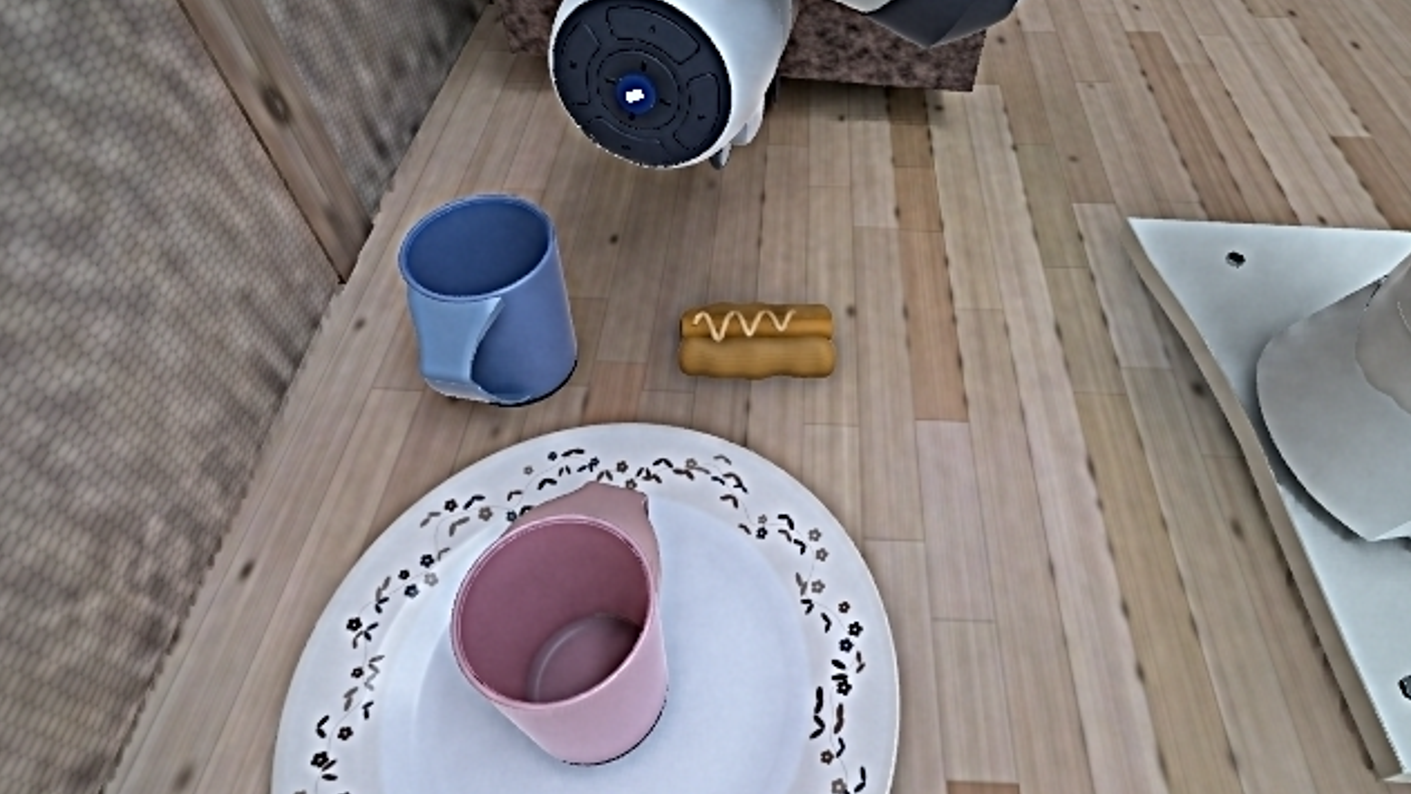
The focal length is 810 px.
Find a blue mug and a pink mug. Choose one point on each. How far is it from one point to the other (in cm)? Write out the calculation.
Blue mug: at (495, 352), depth ~ 43.9 cm
Pink mug: at (533, 591), depth ~ 35.0 cm
Difference across the image ~ 11.3 cm
Depth difference = 43.9 - 35.0 = 8.9 cm
Straight-line distance = sqrt(difference across the image**2 + depth difference**2) = sqrt(11.3**2 + 8.9**2) = 14.4 cm
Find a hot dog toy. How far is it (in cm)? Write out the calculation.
Position in the image: (703, 332)
Edge pixels: (682, 341), (831, 341)
Apparent size = 831 - 682 = 149 px
True size ~ 9.1 cm
Distance from the camera = focal length * true size / apparent size = 810 * 9.1 / 149 = 49.5 cm
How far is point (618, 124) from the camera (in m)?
0.311
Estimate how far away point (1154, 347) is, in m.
0.518
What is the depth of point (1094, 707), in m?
0.379
